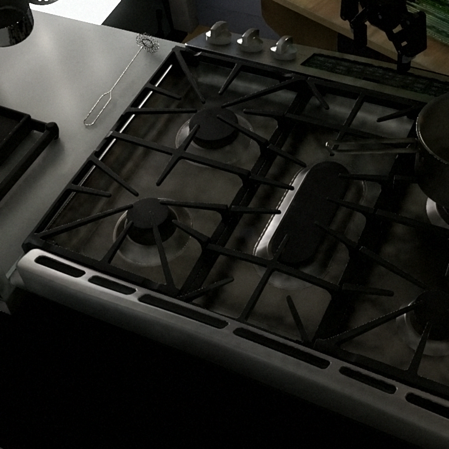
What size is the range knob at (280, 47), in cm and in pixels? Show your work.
Actual size ≈ 4.9 cm
Endpoints: (270, 47), (296, 47)
Size in pixels = 296 − 270 = 26 px
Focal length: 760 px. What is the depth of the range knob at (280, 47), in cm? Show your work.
Distance from the camera = focal length × actual size / size in pixels = 760 × 4.9 / 26 = 143.2 cm
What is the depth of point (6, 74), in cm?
153.4
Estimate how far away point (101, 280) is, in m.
1.123
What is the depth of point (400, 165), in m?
1.257
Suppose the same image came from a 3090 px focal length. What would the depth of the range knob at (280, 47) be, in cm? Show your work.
Distance from the camera = focal length × actual size / size in pixels = 3090 × 4.9 / 26 = 582.3 cm
